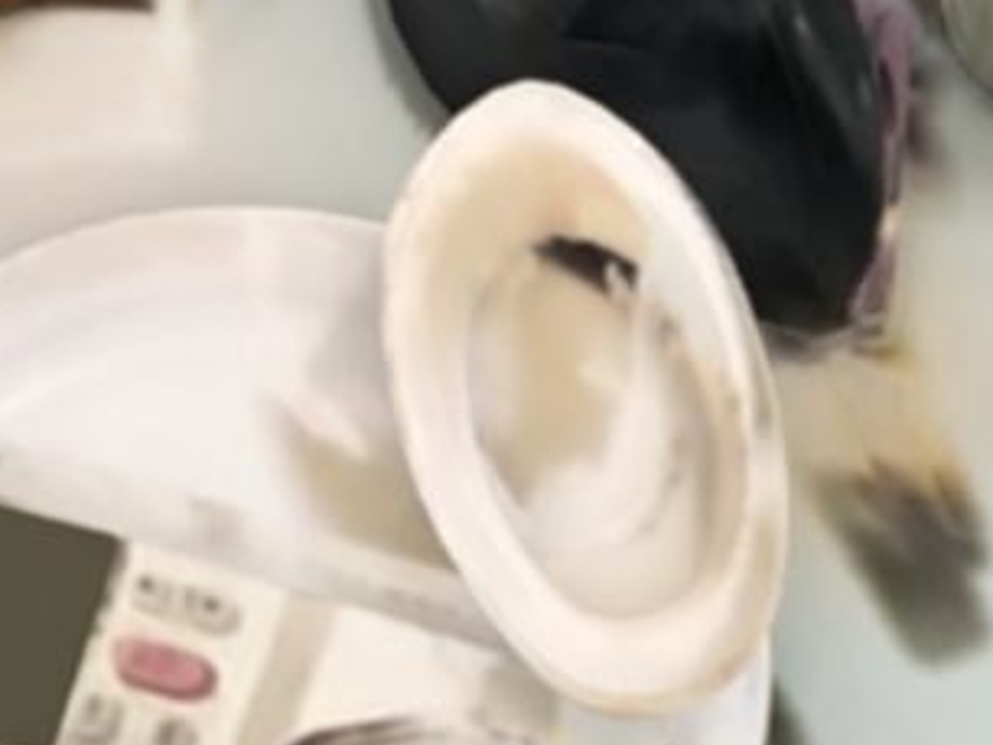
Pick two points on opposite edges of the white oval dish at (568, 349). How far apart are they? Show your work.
Physical size ≈ 6.6 cm
Edges: (410, 460), (761, 343)
Apparent size = √((761 - 410)² + (460 - 343)²) = 370 px
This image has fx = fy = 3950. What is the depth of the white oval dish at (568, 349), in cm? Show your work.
Depth = focal length · physical size / apparent size = 3950 · 6.6 / 370 = 70.5 cm
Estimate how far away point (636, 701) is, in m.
0.694
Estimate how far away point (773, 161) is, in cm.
77.7
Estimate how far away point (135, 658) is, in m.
0.713
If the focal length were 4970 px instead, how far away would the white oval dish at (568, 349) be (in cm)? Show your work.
Depth = focal length · physical size / apparent size = 4970 · 6.6 / 370 = 88.7 cm
